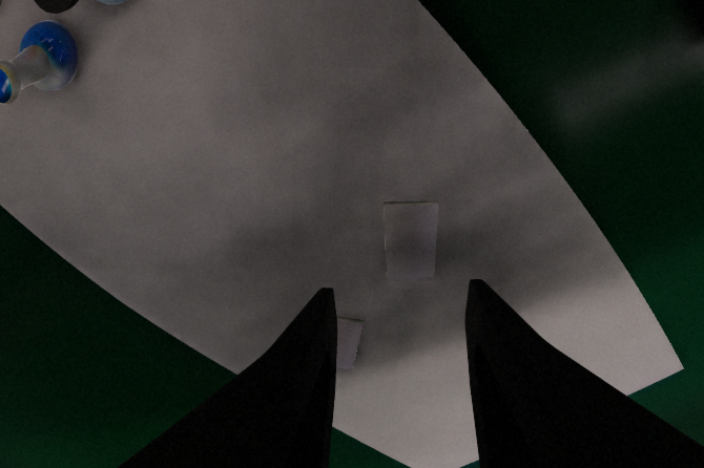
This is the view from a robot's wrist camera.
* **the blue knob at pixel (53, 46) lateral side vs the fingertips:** Left
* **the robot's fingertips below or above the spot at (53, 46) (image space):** Below
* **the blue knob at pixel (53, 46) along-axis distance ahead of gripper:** 21 mm
